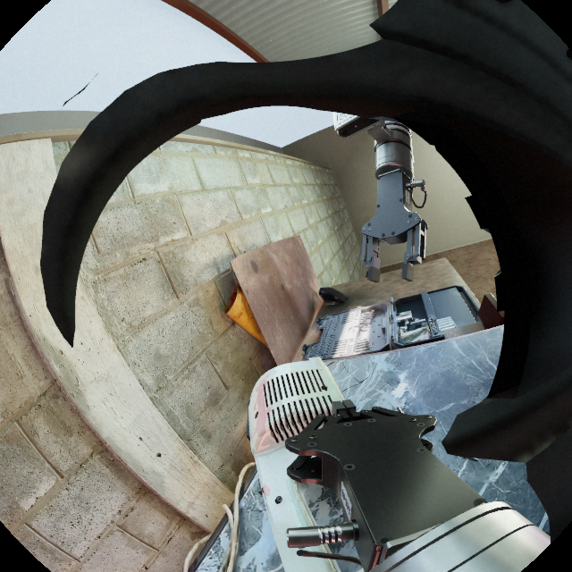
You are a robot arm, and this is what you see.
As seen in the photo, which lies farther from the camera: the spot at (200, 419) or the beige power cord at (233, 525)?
The spot at (200, 419) is farther.

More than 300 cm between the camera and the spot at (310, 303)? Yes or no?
No

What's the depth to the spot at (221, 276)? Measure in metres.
Approximately 1.058 m.

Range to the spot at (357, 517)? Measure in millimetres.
Approximately 61 mm.

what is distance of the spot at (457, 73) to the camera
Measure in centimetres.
It's about 1.0 cm away.

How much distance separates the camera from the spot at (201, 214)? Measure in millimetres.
It's 1025 mm away.

